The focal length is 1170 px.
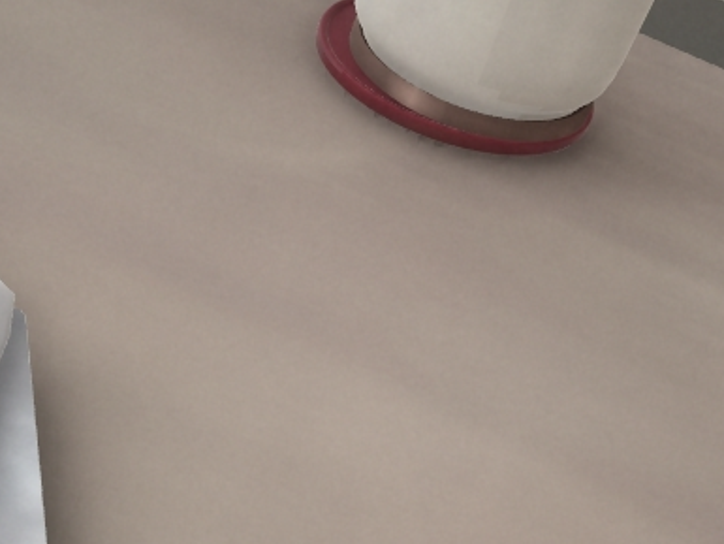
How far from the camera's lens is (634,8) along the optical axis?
0.315 meters

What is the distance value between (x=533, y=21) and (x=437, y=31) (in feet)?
0.084

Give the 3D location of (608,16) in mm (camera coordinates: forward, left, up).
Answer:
(309, -65, 67)

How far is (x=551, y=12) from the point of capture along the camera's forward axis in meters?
0.303

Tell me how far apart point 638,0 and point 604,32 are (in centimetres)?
1.2

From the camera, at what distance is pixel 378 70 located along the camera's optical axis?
1.096 feet

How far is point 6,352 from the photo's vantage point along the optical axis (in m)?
0.203

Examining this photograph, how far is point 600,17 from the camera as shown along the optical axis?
309mm

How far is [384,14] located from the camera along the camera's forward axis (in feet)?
1.060

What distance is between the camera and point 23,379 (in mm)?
200

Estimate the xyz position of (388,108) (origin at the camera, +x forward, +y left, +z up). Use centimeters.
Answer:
(32.9, -0.7, 4.5)

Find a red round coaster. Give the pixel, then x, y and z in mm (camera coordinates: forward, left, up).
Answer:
(390, 108), at (329, -8, 45)

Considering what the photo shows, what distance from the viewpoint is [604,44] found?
12.47 inches

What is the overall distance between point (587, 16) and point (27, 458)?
0.190 meters
